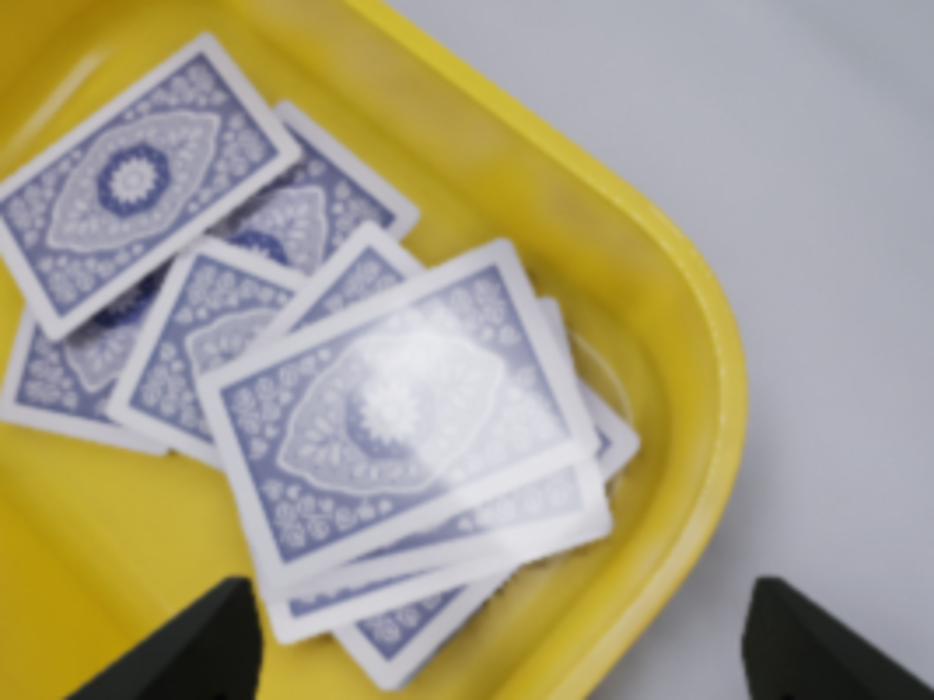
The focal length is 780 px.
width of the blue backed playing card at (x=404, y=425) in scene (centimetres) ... 5.7
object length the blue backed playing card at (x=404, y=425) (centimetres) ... 8.6
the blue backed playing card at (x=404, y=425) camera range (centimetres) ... 18.8
